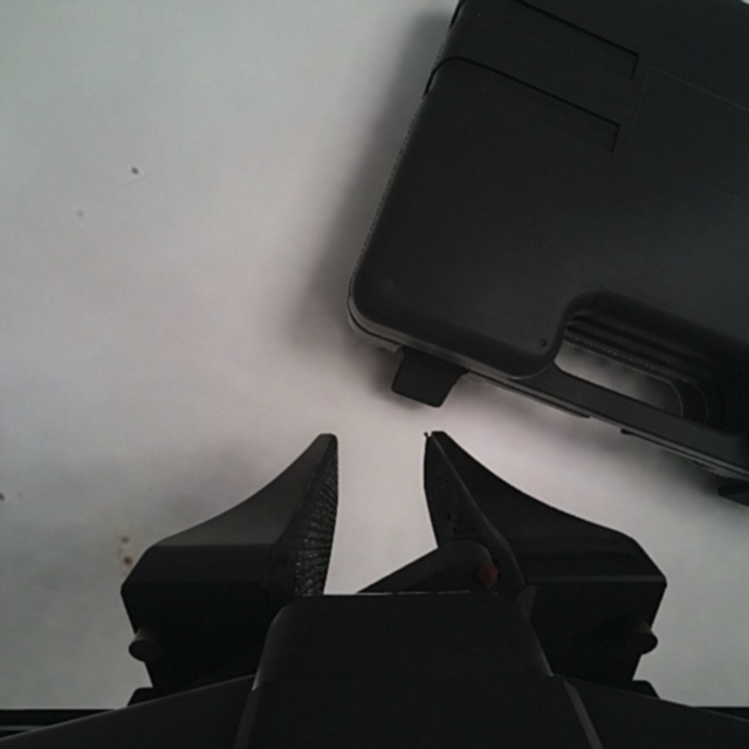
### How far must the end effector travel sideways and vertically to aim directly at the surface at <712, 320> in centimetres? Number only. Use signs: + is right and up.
+13.4, +3.7

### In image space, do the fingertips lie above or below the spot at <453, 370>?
Below.

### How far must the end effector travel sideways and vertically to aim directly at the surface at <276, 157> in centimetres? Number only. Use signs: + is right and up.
-5.4, +10.8

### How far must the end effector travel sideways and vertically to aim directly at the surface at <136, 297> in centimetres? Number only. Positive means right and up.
-11.8, +4.1

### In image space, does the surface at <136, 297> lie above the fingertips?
Yes.

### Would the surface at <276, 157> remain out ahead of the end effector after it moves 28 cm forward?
No.

